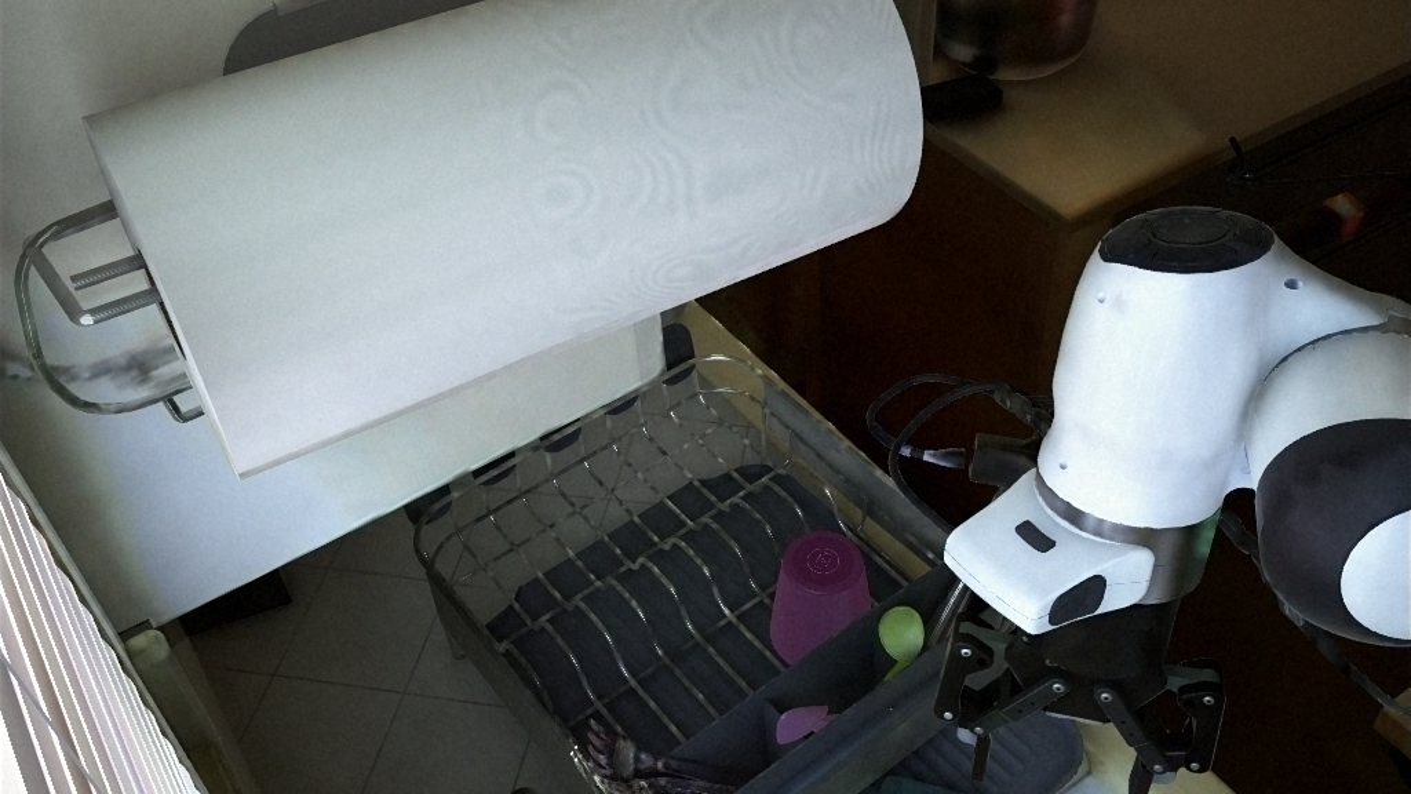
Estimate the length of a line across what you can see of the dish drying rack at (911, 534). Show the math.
True span ≈ 33.4 cm
Opposite edges: (478, 669), (826, 426)
Span in pixels = √((826 − 478)² + (669 − 426)²) = 424 px
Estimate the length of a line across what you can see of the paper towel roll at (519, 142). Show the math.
True span ≈ 12.6 cm
Opposite edges: (465, 7), (597, 337)
Span in pixels = √((597 − 465)² + (337 − 7)²) = 355 px
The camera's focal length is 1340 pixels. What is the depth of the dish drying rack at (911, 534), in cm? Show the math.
Depth = focal length × true span ÷ span in pixels = 1340 × 33.4 ÷ 424 = 105.6 cm
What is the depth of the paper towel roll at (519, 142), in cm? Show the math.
Depth = focal length × true span ÷ span in pixels = 1340 × 12.6 ÷ 355 = 47.6 cm
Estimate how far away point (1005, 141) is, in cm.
150.5
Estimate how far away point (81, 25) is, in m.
0.49
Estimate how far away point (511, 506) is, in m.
1.18
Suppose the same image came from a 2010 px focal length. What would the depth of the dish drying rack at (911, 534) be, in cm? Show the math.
Depth = focal length × true span ÷ span in pixels = 2010 × 33.4 ÷ 424 = 158.3 cm
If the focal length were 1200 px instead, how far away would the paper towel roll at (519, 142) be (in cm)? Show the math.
Depth = focal length × true span ÷ span in pixels = 1200 × 12.6 ÷ 355 = 42.6 cm
